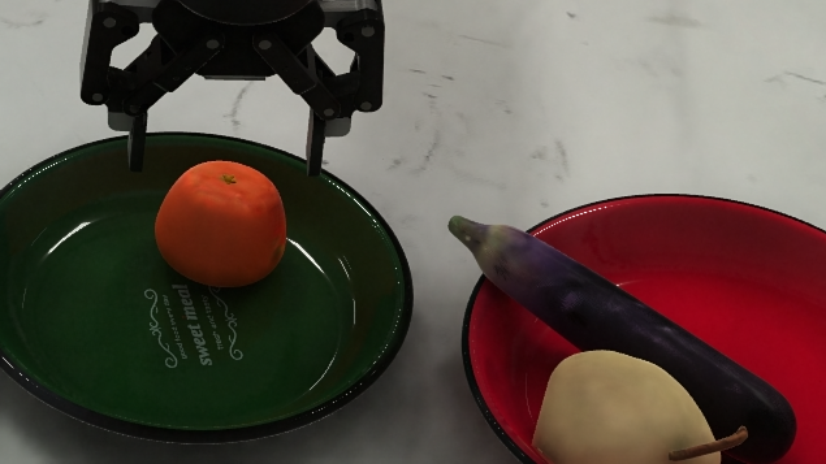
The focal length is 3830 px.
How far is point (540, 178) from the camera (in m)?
2.041
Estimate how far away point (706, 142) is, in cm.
208.0
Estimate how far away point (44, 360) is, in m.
1.886
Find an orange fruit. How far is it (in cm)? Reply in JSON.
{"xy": [239, 211], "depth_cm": 191.0}
